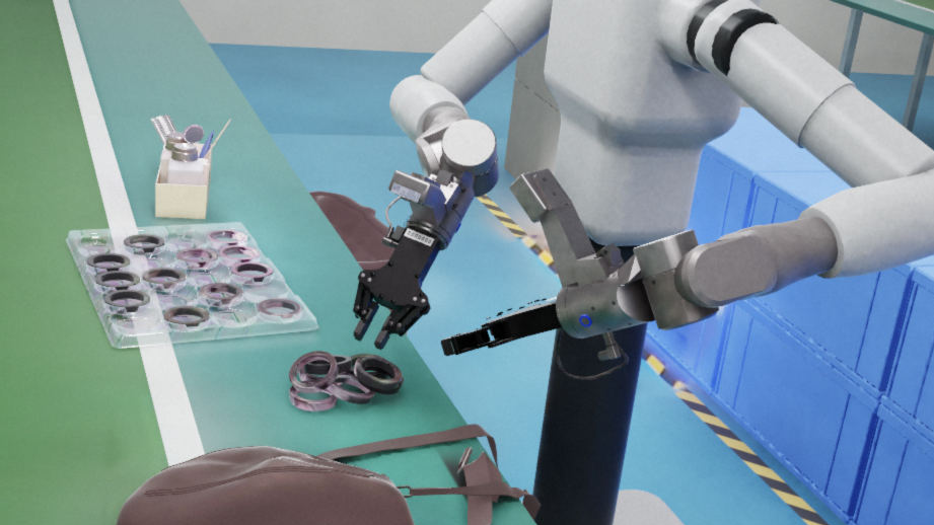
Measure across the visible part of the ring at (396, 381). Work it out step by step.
True span ≈ 5.5 cm
Opposite edges: (355, 365), (400, 380)
Span in pixels = √((400 - 355)² + (380 - 365)²) = 47 px
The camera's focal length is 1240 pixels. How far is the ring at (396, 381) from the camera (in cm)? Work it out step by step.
Distance = focal length · true span / span in pixels = 1240 · 5.5 / 47 = 145.1 cm
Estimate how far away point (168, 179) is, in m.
1.90
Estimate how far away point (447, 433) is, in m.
1.39
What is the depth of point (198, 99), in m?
2.57
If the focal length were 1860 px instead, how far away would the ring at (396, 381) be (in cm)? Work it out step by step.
Distance = focal length · true span / span in pixels = 1860 · 5.5 / 47 = 217.7 cm
